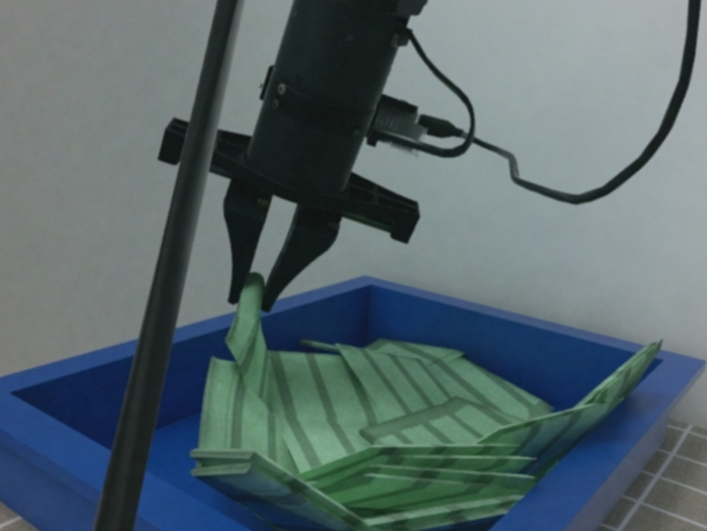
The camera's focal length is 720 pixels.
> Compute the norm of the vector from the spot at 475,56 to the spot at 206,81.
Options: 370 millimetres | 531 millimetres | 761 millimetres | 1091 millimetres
531 millimetres
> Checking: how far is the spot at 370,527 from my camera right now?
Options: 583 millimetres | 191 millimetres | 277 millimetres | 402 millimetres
277 millimetres
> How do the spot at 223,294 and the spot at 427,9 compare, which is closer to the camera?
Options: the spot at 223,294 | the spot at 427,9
the spot at 427,9
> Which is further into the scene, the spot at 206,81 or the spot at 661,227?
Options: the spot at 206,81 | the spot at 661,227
the spot at 661,227
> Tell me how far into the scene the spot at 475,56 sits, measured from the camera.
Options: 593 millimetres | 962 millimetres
593 millimetres
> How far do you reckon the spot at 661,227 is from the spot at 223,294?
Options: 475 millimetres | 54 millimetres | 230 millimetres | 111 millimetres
475 millimetres
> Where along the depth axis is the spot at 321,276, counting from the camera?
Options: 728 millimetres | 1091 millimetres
728 millimetres
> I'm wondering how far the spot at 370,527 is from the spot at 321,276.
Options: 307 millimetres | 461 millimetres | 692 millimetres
461 millimetres
